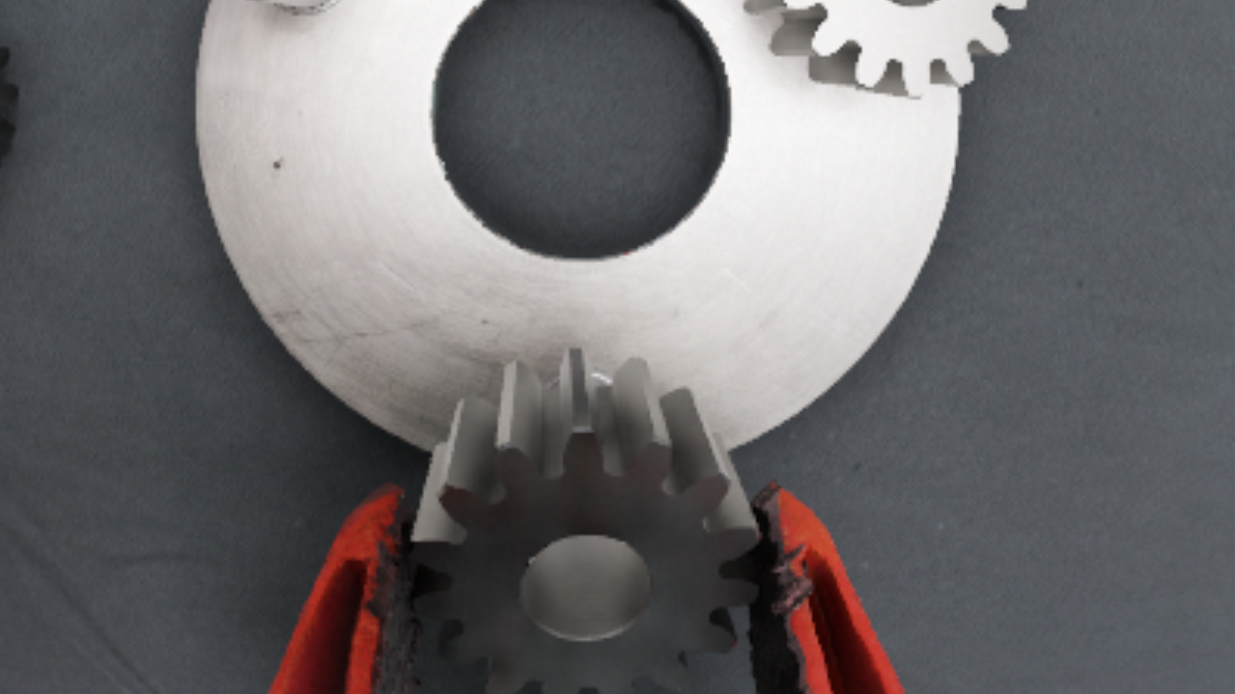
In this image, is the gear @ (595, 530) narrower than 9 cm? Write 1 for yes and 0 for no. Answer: 1
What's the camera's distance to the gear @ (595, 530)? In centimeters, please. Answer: 9.4 cm
